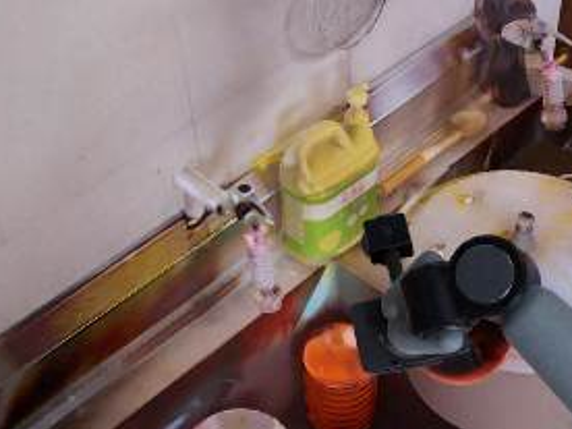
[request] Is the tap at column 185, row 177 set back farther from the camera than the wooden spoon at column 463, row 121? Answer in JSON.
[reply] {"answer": false}
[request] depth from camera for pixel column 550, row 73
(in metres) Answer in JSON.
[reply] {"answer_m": 1.58}
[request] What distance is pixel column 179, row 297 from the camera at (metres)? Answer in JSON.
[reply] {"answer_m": 1.47}
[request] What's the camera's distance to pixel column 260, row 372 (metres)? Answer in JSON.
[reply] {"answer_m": 1.56}
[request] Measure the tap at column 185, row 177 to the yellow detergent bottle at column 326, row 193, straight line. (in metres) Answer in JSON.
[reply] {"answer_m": 0.20}
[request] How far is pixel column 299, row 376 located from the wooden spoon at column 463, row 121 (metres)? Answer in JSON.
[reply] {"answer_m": 0.51}
